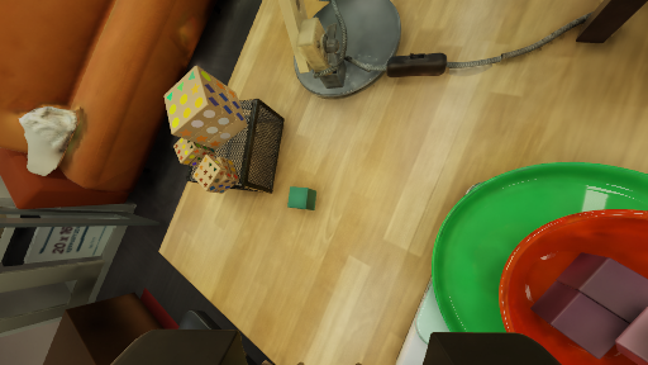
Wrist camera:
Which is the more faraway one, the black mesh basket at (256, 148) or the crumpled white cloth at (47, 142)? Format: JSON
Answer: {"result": "crumpled white cloth"}
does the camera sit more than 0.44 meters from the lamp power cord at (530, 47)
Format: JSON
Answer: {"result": false}
